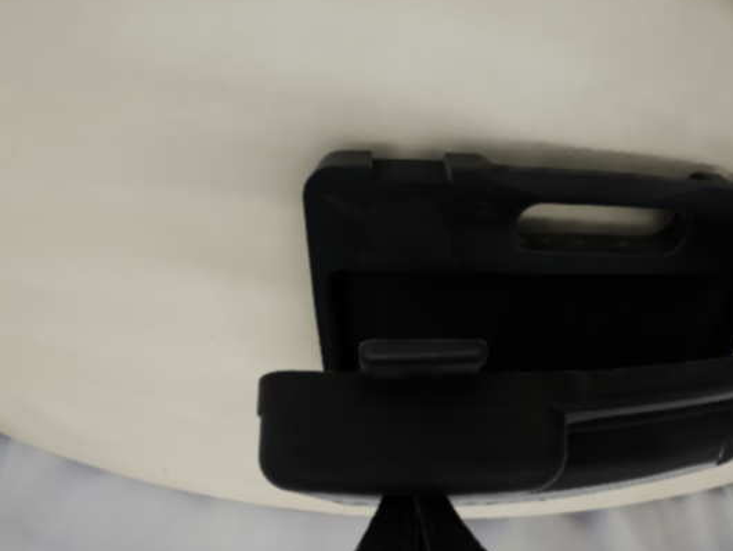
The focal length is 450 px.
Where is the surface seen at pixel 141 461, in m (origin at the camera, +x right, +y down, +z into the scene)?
(-0.228, 0.189, 0.385)

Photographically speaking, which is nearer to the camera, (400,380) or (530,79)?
(400,380)

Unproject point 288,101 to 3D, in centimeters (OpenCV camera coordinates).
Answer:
(-3.5, -7.7, 18.6)

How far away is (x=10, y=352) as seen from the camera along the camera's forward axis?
1.014 ft

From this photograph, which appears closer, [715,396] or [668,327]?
[715,396]

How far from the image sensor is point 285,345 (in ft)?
0.890

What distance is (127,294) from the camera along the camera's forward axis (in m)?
0.256

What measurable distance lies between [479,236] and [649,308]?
0.138m

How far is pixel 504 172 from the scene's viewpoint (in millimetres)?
168

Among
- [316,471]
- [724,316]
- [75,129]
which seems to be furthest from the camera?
[724,316]

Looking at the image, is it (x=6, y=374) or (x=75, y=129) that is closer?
(x=75, y=129)

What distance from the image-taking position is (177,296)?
25.4cm

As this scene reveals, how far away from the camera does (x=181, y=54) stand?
173 millimetres

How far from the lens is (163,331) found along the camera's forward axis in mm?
273

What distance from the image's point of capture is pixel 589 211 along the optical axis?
20.7cm

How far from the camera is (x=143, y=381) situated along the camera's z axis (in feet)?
1.004

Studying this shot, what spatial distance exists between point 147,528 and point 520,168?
0.465 metres

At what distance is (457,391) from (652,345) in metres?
0.222

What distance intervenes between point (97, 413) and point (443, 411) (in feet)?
1.209

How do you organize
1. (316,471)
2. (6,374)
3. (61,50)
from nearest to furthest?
(316,471), (61,50), (6,374)

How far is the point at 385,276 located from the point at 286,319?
2.70 inches

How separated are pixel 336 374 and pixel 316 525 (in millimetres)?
372

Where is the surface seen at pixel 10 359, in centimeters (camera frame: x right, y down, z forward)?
(-32.9, 8.0, 31.5)
